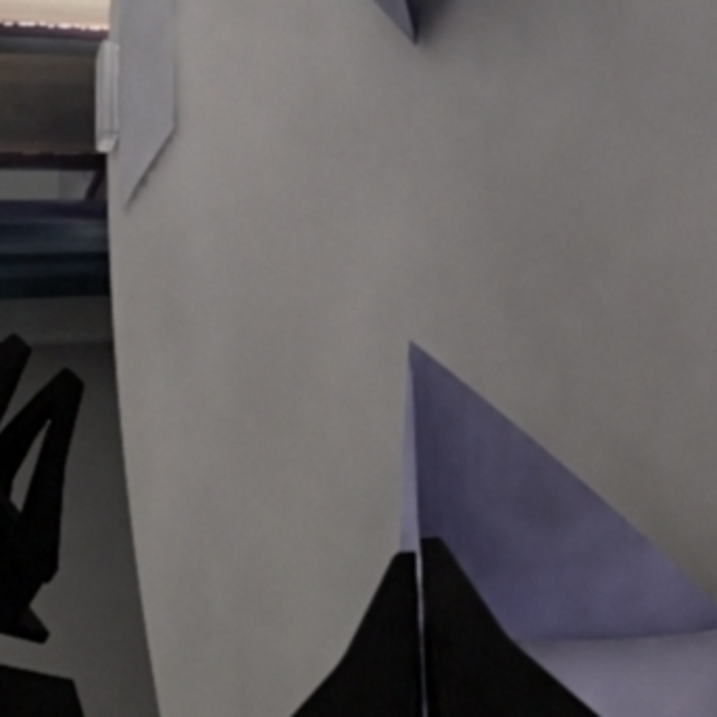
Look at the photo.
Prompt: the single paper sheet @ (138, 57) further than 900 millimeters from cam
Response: no

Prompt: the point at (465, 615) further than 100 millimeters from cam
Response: no

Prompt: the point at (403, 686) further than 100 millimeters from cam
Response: no

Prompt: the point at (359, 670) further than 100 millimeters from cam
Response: no

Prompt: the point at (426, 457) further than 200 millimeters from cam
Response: no

